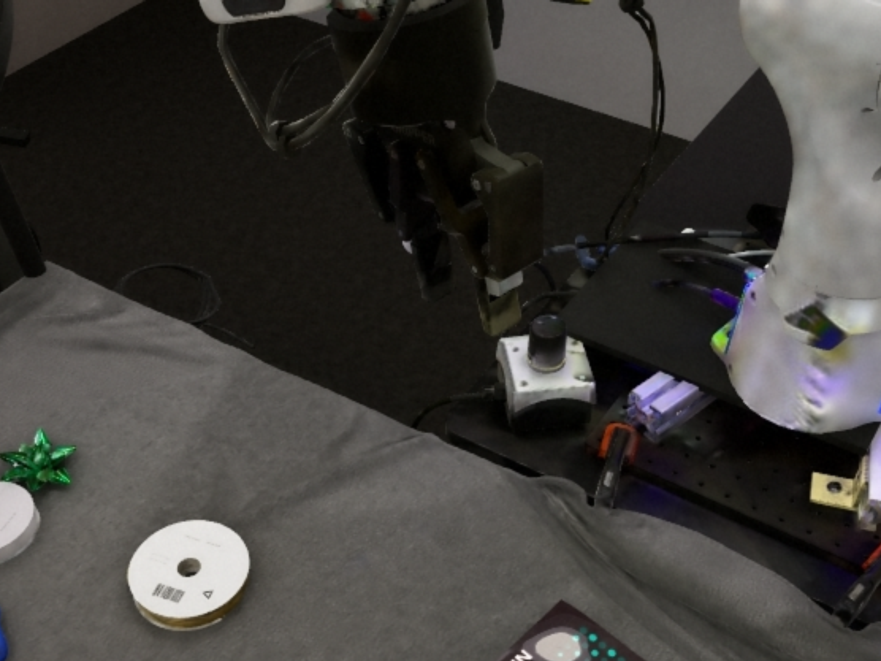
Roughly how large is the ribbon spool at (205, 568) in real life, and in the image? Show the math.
Real size ≈ 9.8 cm
Opposite edges: (133, 595), (248, 554)
Size in the image = √((248 − 133)² + (595 − 554)²) = 122 px
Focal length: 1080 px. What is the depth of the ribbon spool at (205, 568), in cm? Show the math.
Depth = focal length × real size / size in the image = 1080 × 9.8 / 122 = 86.8 cm
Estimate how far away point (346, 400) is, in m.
1.067
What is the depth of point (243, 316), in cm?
225.5
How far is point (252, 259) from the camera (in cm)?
238.4
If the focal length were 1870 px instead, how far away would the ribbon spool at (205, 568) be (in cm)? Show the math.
Depth = focal length × real size / size in the image = 1870 × 9.8 / 122 = 150.2 cm
